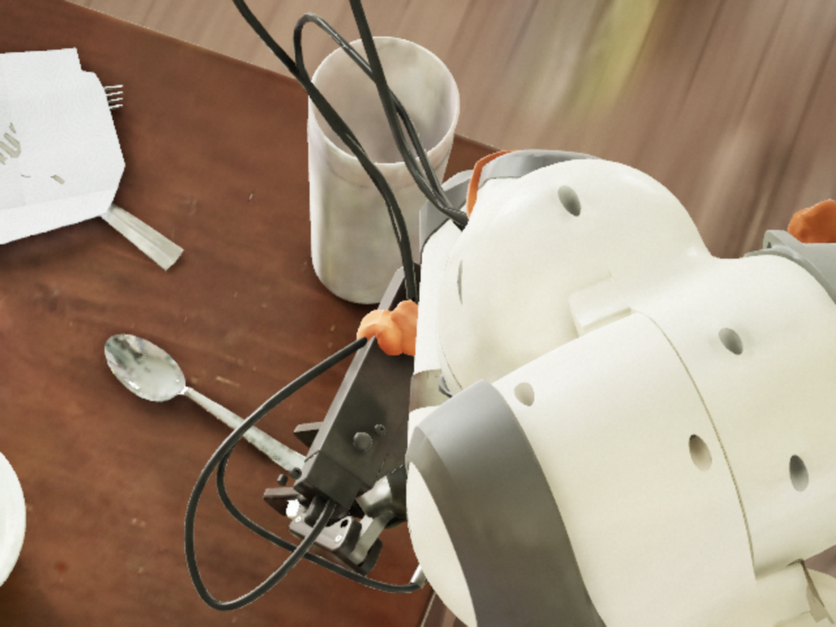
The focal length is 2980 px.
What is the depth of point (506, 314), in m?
1.159
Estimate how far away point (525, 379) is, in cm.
109.7
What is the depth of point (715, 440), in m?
1.068
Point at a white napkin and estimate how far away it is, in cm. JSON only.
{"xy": [34, 93], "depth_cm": 196.5}
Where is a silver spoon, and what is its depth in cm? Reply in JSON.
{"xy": [132, 370], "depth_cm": 188.3}
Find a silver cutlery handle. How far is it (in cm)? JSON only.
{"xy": [123, 224], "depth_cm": 192.9}
